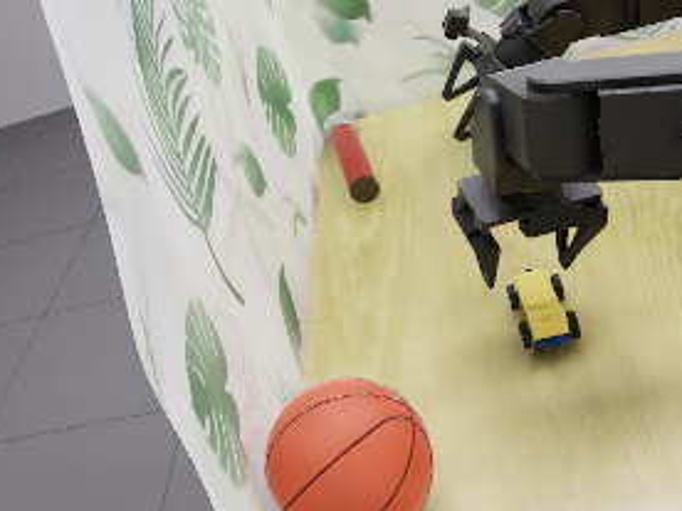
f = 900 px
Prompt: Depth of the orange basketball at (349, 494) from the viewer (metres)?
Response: 0.64 m.

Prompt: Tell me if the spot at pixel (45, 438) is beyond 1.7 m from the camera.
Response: Yes.

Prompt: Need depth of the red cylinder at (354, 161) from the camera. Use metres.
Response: 1.22 m.

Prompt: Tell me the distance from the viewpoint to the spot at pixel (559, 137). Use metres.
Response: 0.65 m.

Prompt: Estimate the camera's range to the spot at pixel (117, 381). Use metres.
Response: 2.36 m.

